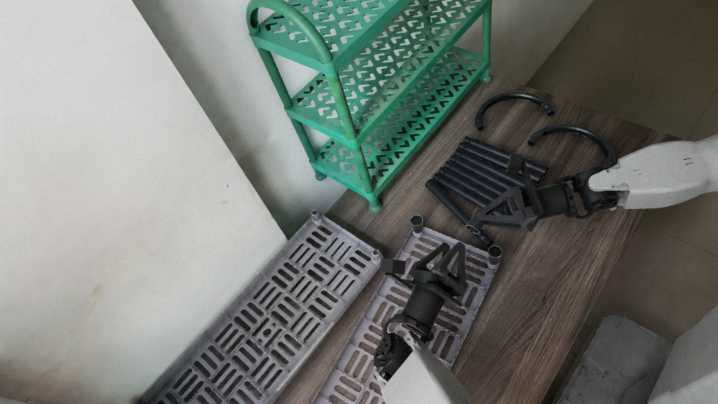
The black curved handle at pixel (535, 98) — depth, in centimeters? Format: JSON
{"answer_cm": 119.1}
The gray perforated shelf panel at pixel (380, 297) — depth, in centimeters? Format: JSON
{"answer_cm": 97.2}
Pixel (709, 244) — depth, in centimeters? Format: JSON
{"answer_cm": 165.4}
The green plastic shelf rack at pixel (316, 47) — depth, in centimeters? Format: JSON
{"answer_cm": 72.2}
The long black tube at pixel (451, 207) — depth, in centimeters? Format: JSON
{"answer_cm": 104.0}
